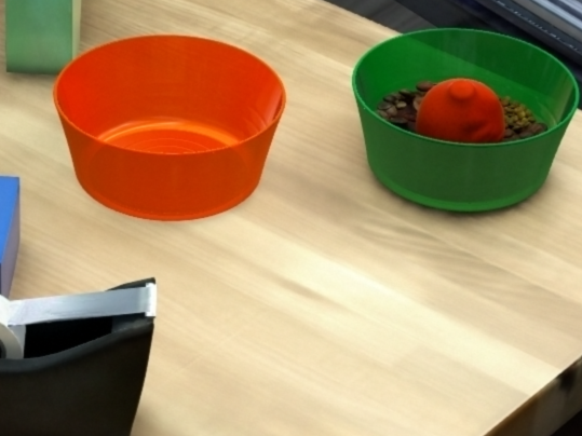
### I want to know how far the point at (321, 305) is from the camera.
1.32 m.

### how far is the green bowl at (408, 167) from the point at (192, 391) in real life
0.19 m.

### How much further away from here is the green bowl at (408, 167) than the black tape dispenser at (100, 364)?
0.19 m.

